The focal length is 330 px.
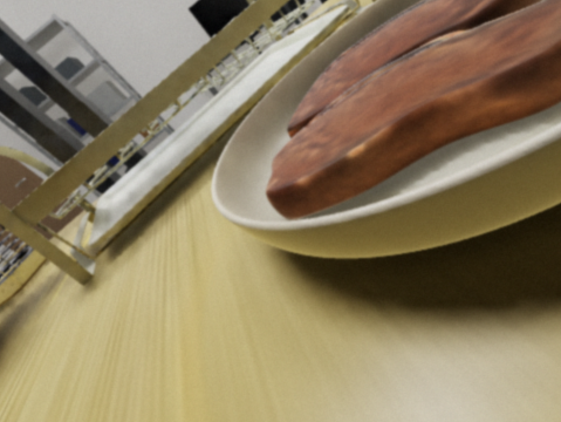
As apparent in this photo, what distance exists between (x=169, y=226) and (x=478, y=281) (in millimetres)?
242

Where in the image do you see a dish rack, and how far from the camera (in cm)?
[190,70], 30.2 cm

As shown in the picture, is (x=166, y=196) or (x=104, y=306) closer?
(x=104, y=306)

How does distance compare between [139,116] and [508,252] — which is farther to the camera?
[139,116]

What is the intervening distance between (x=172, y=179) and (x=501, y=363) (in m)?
0.316

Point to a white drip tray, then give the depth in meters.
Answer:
(301,40), 0.452 meters

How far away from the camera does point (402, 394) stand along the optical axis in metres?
0.076

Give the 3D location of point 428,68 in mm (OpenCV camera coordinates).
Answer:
(57, -55, 122)

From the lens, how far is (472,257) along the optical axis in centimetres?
8.7

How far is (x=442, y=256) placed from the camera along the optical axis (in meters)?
0.093

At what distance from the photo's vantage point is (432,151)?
0.118m

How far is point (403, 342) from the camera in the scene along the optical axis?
3.30 inches

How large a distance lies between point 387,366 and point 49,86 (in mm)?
915

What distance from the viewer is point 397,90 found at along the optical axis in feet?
0.412

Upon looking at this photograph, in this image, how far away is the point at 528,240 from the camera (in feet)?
0.262

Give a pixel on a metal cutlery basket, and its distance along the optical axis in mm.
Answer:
(32,261), 525 mm

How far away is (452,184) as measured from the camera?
6.1 cm

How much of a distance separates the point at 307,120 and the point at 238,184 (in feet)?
0.180

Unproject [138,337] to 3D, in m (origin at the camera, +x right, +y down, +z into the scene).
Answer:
(-0.073, 0.065, 0.179)
